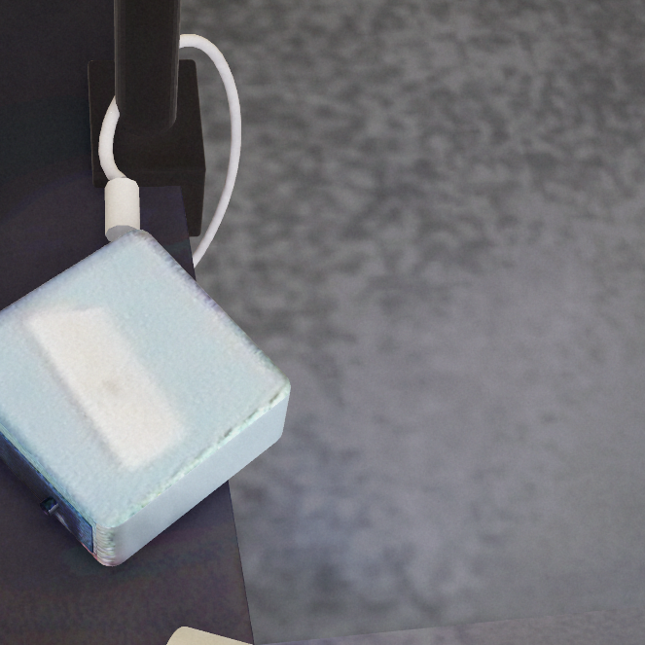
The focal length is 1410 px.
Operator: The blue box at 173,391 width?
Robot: roughly 12.3 centimeters
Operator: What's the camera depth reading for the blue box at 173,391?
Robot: roughly 64.1 centimeters
